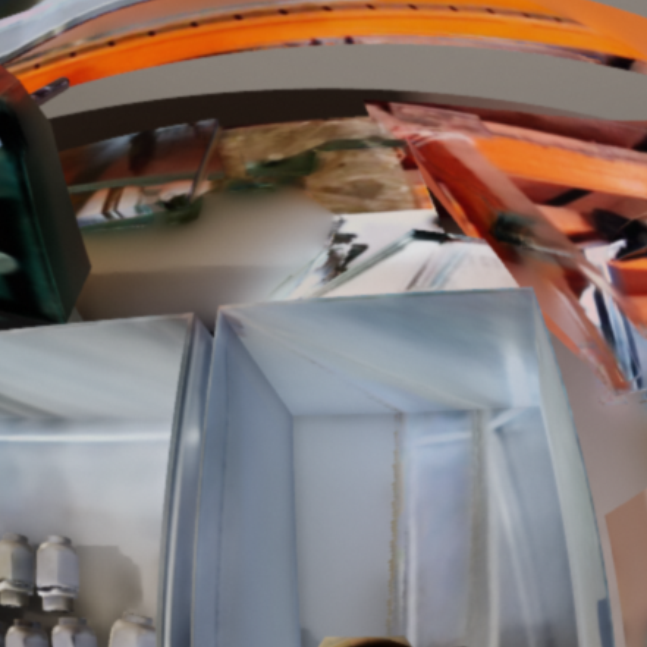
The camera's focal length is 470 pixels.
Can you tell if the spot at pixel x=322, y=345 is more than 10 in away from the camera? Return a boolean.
False
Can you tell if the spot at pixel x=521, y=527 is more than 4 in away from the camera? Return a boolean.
True
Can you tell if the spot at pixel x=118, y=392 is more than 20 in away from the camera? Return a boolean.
False
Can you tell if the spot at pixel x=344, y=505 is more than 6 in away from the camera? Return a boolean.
True
